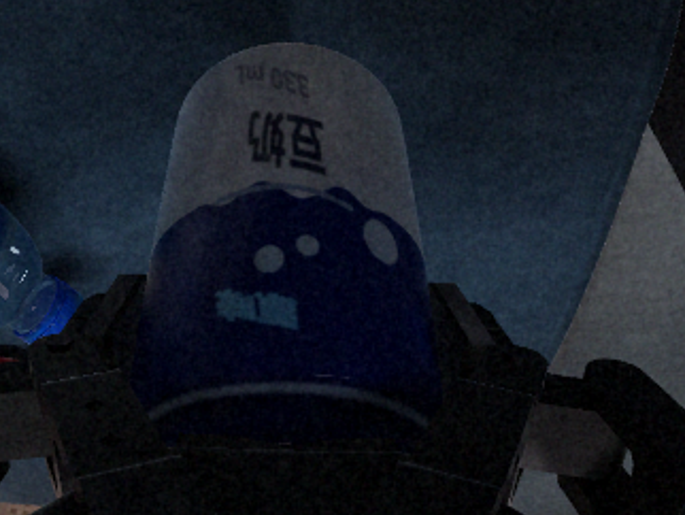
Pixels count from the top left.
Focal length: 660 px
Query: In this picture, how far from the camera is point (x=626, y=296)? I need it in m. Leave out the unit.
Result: 1.756
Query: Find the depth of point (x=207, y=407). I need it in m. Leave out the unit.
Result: 0.106
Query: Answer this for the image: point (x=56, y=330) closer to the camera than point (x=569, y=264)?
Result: yes
